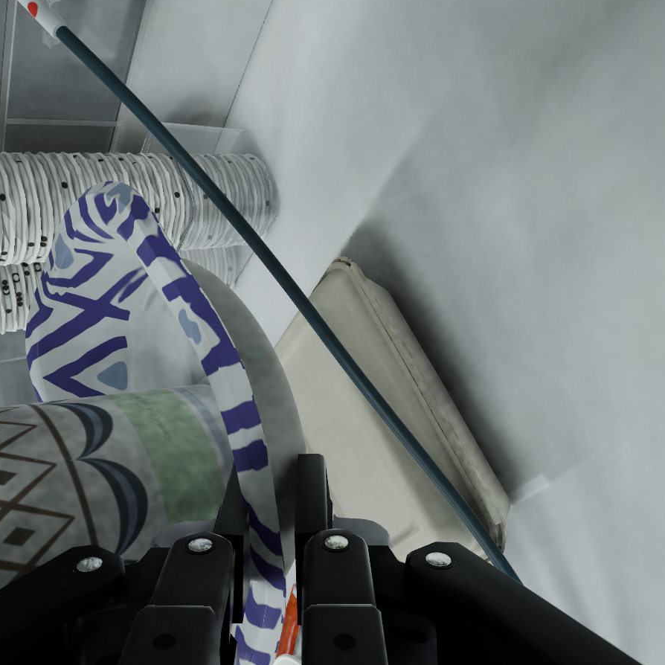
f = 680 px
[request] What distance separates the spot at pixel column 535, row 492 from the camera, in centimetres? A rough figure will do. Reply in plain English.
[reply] Seen from the camera, the spot at pixel column 535, row 492 lies at a depth of 45 centimetres.
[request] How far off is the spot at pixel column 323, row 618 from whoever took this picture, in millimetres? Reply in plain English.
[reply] The depth of the spot at pixel column 323, row 618 is 100 millimetres.
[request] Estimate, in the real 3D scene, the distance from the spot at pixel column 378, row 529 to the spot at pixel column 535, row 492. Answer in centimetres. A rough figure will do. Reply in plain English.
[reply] Measured in 3D, the distance from the spot at pixel column 378, row 529 to the spot at pixel column 535, row 492 is 34 centimetres.
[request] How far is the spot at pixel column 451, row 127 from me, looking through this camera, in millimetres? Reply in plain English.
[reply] The distance from the camera to the spot at pixel column 451, row 127 is 456 millimetres.
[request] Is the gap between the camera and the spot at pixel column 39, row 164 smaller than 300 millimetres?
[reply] Nope.
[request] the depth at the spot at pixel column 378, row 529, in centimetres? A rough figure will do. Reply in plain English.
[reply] The distance from the camera to the spot at pixel column 378, row 529 is 14 centimetres.
